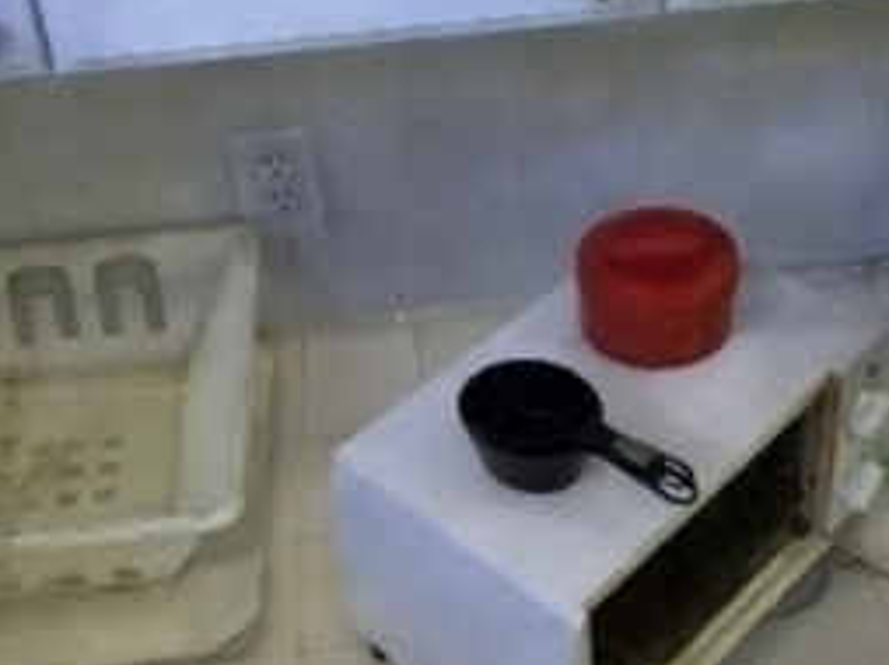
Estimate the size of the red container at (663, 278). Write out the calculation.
Actual size ≈ 11.4 cm
Opposite edges: (578, 288), (738, 288)
Size in the image = 738 − 578 = 160 px
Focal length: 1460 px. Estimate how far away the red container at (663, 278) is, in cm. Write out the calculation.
Depth = focal length × actual size / size in the image = 1460 × 11.4 / 160 = 104.0 cm
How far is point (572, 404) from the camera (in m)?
0.987
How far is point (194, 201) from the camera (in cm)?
133.0
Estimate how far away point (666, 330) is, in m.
1.032
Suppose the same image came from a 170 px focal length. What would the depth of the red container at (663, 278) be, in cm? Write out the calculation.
Depth = focal length × actual size / size in the image = 170 × 11.4 / 160 = 12.1 cm
